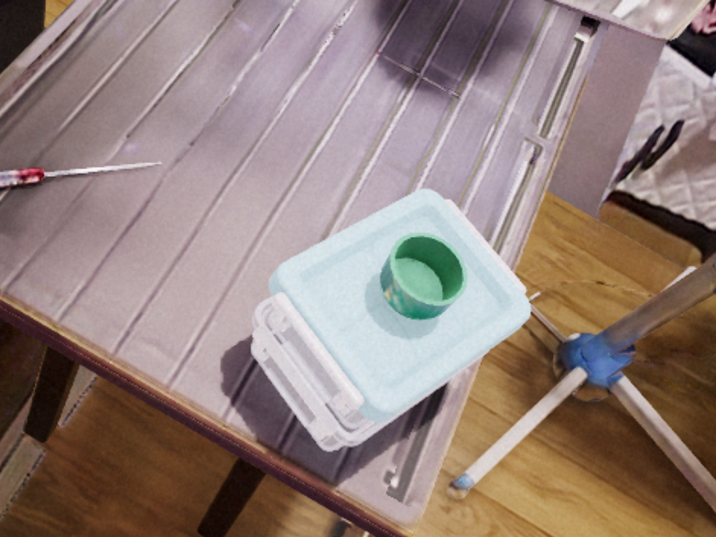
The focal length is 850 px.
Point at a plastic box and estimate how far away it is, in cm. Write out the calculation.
Position in the image: (297, 355)
Edges: (272, 308), (362, 427)
Span in pixels = sqrt((362 - 272)**2 + (427 - 308)**2) = 149 px
True span ~ 7.5 cm
Distance = focal length * true span / span in pixels = 850 * 7.5 / 149 = 42.8 cm
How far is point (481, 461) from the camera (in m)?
1.169
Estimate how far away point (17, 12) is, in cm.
75.8
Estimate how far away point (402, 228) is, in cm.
45.2
